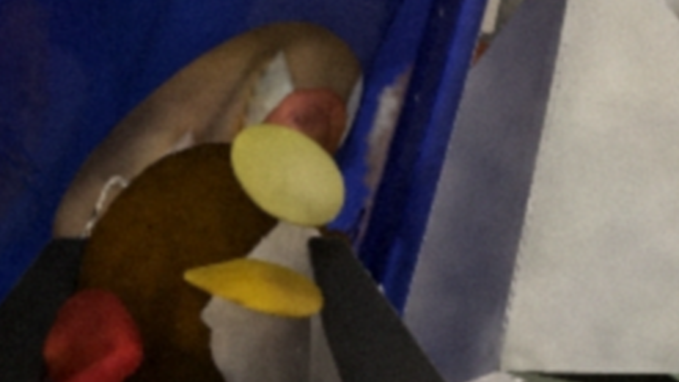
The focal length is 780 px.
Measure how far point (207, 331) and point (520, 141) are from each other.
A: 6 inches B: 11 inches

A

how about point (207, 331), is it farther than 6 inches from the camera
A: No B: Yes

A

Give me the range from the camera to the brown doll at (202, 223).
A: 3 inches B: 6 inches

A

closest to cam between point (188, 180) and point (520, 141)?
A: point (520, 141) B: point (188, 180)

B

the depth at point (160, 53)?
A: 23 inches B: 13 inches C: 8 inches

B

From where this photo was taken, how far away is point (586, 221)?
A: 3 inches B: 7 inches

B

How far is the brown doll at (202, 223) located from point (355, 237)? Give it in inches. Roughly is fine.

5 inches

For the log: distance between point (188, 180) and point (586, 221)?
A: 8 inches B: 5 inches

B

